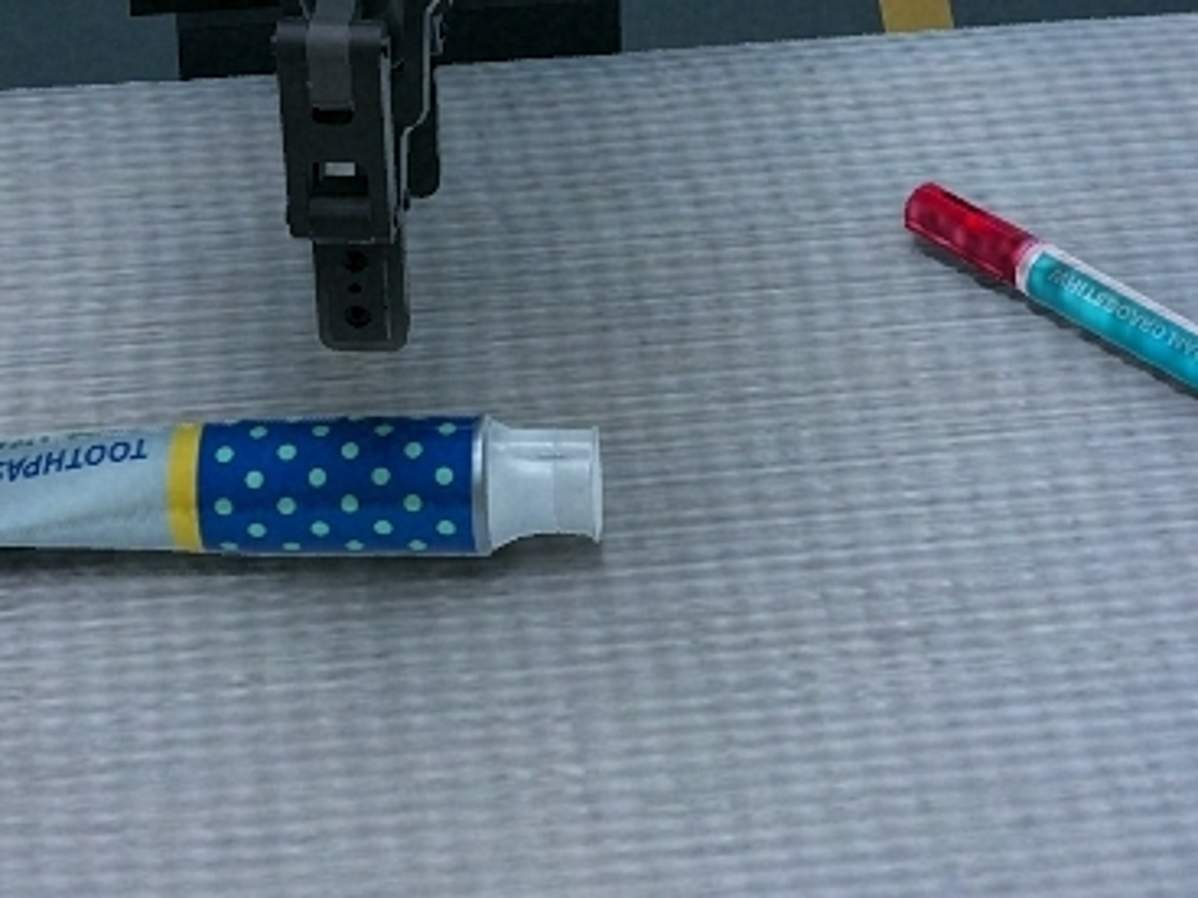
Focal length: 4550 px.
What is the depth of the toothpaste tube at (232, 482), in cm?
117.2
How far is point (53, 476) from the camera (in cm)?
118.9
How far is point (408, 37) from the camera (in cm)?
108.2
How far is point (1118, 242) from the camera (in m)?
1.328
